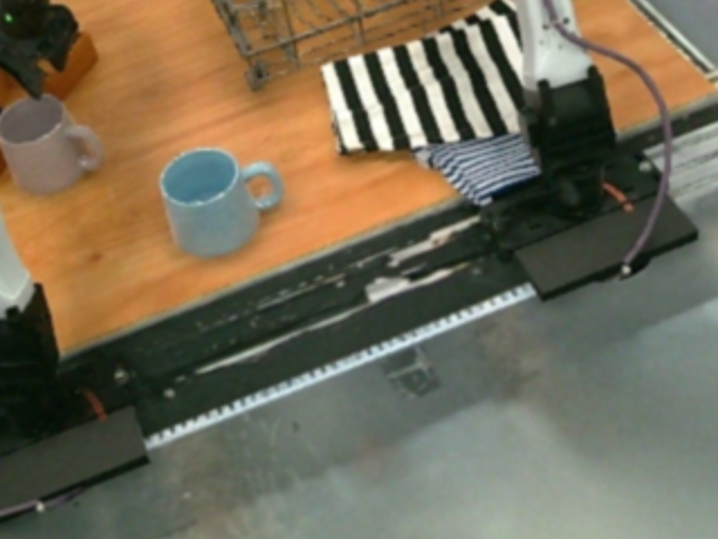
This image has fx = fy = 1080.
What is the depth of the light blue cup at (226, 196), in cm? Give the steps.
True span ≈ 13.6 cm
Opposite edges: (166, 214), (282, 181)
Span in the image = √((282 − 166)² + (214 − 181)²) = 121 px
Distance = focal length × true span / span in the image = 1080 × 13.6 / 121 = 121.4 cm
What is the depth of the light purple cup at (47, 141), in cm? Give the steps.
True span ≈ 10.4 cm
Opposite edges: (6, 162), (80, 125)
Span in the image = √((80 − 6)² + (162 − 125)²) = 83 px
Distance = focal length × true span / span in the image = 1080 × 10.4 / 83 = 135.3 cm
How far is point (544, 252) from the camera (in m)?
1.142
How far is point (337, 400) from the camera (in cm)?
108.3
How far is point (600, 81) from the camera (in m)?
1.081
